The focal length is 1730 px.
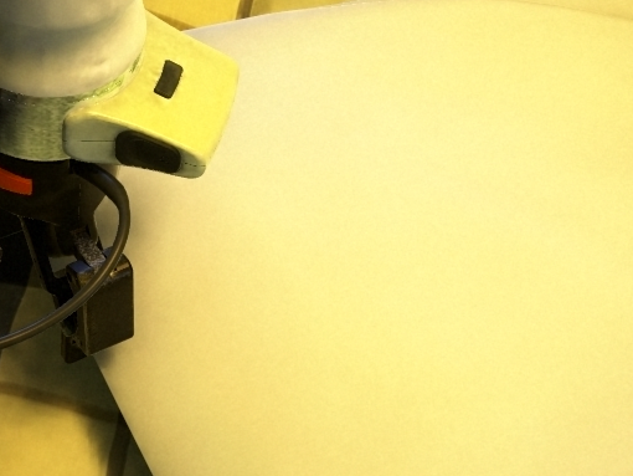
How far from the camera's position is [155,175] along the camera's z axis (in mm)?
932

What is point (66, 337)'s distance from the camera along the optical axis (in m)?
0.906

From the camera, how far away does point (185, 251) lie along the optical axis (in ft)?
2.999

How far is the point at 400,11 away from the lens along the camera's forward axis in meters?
1.028

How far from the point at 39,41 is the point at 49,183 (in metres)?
0.100

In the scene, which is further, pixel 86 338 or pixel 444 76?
pixel 444 76

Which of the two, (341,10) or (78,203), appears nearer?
(78,203)

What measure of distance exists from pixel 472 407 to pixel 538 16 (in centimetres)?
26.5

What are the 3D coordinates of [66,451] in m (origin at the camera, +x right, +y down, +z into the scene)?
(-0.135, 0.115, 0.934)

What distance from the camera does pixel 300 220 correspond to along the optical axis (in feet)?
3.020

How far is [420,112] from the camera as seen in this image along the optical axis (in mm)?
987

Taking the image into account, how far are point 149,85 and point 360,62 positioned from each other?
237mm

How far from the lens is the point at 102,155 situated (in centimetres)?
79.2

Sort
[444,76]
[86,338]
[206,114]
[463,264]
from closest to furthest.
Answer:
1. [206,114]
2. [86,338]
3. [463,264]
4. [444,76]

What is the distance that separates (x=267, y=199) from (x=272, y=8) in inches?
10.65

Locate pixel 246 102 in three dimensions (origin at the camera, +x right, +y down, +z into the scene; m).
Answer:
(-0.039, -0.076, 0.967)

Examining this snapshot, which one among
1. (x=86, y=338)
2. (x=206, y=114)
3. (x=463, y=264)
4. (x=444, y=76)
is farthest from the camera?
(x=444, y=76)

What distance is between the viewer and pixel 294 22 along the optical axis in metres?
1.020

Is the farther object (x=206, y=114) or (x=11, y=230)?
(x=11, y=230)

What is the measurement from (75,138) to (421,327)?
0.222 m

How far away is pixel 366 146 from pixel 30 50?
26.5cm

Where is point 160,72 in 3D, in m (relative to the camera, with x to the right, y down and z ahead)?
(-0.071, -0.076, 0.795)

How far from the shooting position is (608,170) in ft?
3.224
